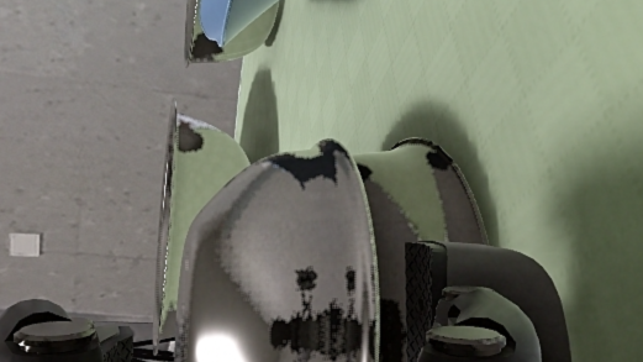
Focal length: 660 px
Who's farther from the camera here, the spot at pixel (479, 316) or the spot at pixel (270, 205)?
The spot at pixel (270, 205) is deeper.

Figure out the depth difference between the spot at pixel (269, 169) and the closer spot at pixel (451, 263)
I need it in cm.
Depth difference is 9.5 cm.

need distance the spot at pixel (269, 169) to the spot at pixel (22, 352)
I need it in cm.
Looks like 14.7 cm.

